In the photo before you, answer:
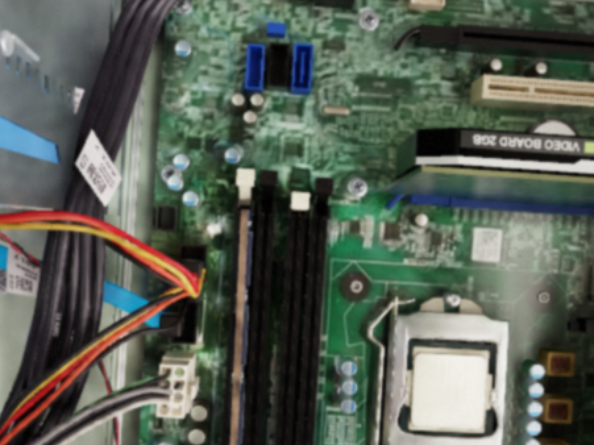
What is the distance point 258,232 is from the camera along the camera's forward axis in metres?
0.247

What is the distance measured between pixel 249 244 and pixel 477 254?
15.2 cm

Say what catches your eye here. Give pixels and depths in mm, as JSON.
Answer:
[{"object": "cpu chip", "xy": [436, 387], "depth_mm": 247}, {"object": "ram module", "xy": [239, 328], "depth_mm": 121}]

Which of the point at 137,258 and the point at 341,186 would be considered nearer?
the point at 137,258

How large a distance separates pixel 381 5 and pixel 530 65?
0.064 metres

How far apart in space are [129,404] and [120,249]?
0.170 ft

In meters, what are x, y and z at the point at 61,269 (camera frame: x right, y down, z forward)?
(-0.074, 0.015, 0.202)

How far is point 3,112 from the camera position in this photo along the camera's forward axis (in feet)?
0.503

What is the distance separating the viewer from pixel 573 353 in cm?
24.9

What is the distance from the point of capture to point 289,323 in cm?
25.0

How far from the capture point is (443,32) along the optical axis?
0.816ft

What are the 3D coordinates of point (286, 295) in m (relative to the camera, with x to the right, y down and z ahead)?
(-0.004, 0.028, 0.247)

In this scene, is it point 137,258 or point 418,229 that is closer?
point 137,258

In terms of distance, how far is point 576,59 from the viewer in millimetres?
258

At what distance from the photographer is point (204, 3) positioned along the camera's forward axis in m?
0.253

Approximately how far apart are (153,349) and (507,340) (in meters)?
0.137

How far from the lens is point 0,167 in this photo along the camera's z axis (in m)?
0.154
